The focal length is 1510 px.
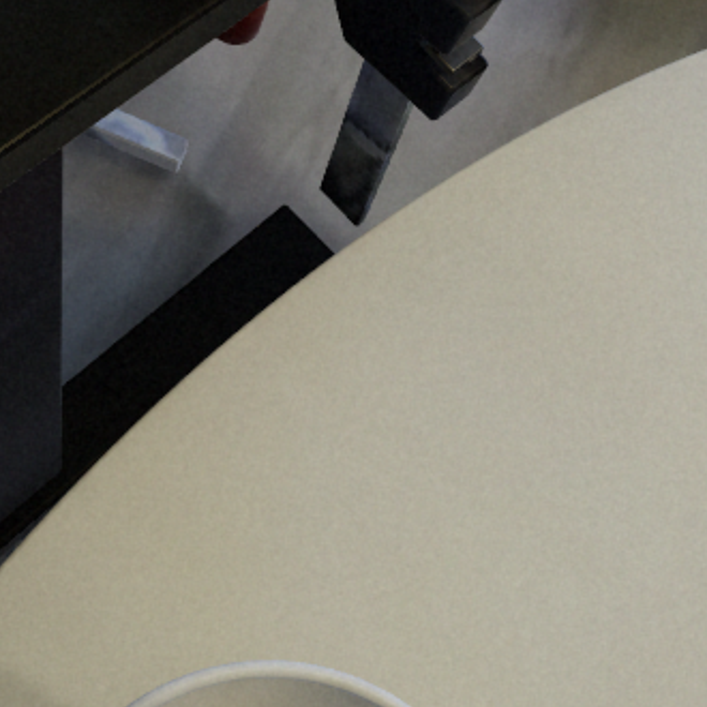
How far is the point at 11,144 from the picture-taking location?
1.111 feet

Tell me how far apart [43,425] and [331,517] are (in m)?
0.543

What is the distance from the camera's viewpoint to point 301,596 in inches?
15.74

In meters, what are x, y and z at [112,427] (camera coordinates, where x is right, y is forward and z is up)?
(-0.169, 1.078, -0.052)

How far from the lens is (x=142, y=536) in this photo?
1.305 ft

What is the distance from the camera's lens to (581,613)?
412 millimetres

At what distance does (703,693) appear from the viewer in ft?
1.347

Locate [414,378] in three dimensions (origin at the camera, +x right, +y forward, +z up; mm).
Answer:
(17, 425, -7)

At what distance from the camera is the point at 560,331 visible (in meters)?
0.438

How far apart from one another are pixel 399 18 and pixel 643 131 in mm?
87

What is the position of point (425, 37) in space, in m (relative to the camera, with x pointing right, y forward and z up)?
(0.021, 0.433, 0.091)

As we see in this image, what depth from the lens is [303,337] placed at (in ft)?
1.389

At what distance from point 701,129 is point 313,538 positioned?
0.182 meters

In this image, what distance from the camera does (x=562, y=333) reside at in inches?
17.25

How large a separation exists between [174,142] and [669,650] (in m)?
0.901

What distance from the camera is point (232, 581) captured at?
0.398 m
